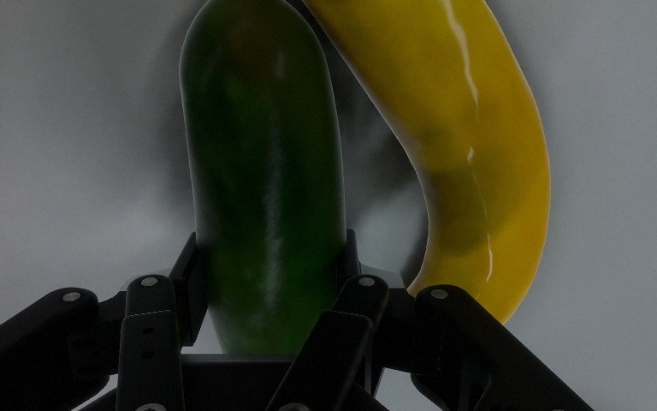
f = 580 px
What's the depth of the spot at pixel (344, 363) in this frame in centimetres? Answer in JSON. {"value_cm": 11.5}
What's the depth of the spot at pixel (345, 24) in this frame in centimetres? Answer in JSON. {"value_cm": 14.1}
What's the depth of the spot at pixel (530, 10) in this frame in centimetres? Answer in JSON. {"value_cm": 16.8}
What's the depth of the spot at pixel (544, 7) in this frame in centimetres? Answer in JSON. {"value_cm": 16.7}
